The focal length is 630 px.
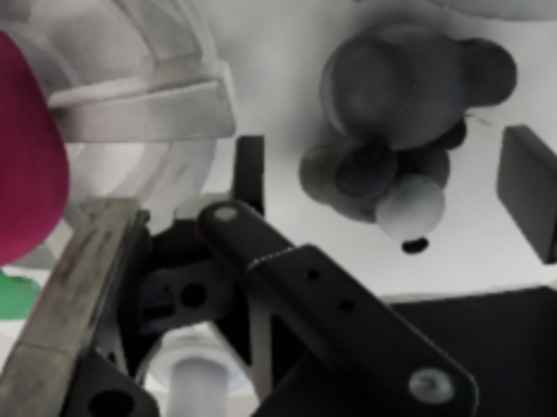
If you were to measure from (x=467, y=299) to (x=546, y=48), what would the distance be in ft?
0.324

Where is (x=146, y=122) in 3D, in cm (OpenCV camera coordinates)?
(-3.2, -2.0, 14.7)

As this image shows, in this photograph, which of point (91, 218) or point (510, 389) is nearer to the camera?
point (510, 389)

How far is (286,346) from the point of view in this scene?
0.104m

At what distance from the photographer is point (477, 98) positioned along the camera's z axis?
0.147 metres

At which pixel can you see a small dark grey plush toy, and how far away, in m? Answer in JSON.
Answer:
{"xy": [401, 96], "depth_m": 0.130}

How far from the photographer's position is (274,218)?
0.205m

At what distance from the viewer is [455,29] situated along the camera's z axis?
16.0 centimetres

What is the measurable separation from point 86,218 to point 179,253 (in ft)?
0.061

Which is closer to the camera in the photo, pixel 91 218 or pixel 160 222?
pixel 91 218

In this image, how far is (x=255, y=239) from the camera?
0.366 feet

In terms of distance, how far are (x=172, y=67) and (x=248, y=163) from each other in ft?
0.100

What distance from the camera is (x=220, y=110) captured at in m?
0.145

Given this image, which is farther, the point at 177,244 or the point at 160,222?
the point at 160,222

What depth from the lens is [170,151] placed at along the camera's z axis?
0.171 meters

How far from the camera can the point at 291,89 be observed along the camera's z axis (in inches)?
6.78

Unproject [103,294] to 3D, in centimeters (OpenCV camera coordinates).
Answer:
(-2.6, 1.4, 9.3)

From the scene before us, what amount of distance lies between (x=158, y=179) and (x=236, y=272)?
0.080 m
